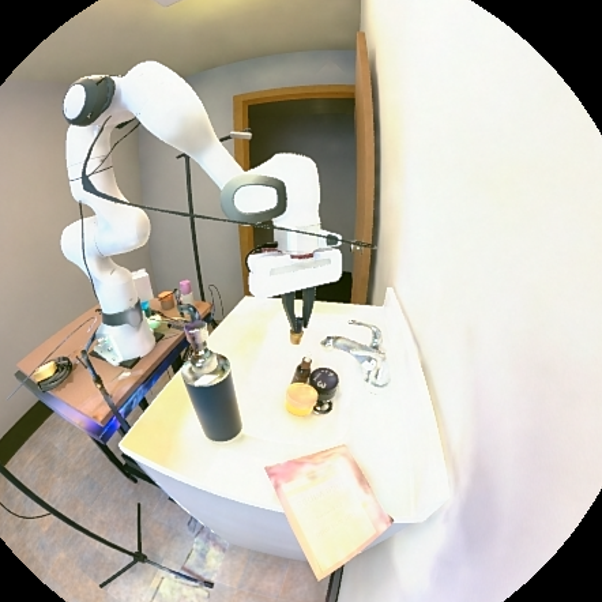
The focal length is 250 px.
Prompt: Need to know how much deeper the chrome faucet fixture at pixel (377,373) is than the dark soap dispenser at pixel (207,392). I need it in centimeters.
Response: ~14.9cm

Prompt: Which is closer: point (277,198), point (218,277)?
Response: point (277,198)

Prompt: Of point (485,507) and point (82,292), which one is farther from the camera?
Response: point (82,292)

